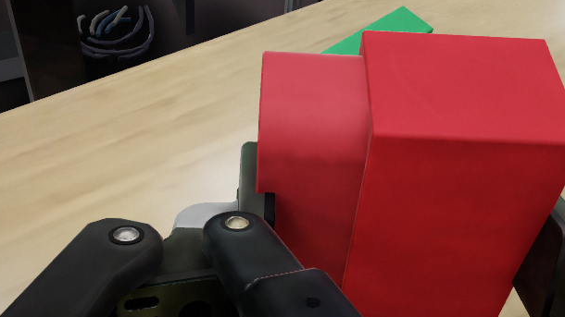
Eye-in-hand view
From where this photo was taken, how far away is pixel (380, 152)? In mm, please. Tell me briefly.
The depth of pixel (380, 152) is 126 millimeters.

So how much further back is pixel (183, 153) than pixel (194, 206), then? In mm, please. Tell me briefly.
The range offset of pixel (183, 153) beyond pixel (194, 206) is 159 millimeters.

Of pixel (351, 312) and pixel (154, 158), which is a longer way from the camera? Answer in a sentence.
Comparing pixel (154, 158) and pixel (351, 312), the more distant object is pixel (154, 158).

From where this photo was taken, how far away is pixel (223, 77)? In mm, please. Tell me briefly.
The camera's distance to pixel (223, 77) comes out to 333 millimeters.

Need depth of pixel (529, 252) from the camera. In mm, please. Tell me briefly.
The range from the camera to pixel (529, 252) is 146 millimeters.

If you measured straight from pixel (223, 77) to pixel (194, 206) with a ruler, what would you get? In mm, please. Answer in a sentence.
Measured point to point, pixel (223, 77) and pixel (194, 206) are 204 millimeters apart.

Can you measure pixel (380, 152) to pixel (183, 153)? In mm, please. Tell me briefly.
The distance of pixel (380, 152) from pixel (183, 153) is about 180 millimeters.

